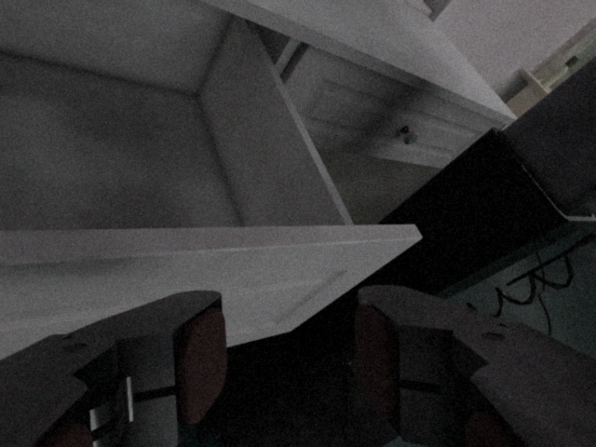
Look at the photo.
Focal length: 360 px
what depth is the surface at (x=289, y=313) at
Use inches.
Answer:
Approximately 15.1 in.
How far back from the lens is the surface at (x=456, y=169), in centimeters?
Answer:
Approximately 47.4 cm.
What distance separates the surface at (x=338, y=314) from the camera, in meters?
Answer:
Approximately 0.645 m.
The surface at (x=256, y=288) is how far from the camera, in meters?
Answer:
Approximately 0.276 m.
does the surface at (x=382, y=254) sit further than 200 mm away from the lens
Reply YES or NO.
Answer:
YES.
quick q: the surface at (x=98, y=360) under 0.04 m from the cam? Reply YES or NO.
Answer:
NO.
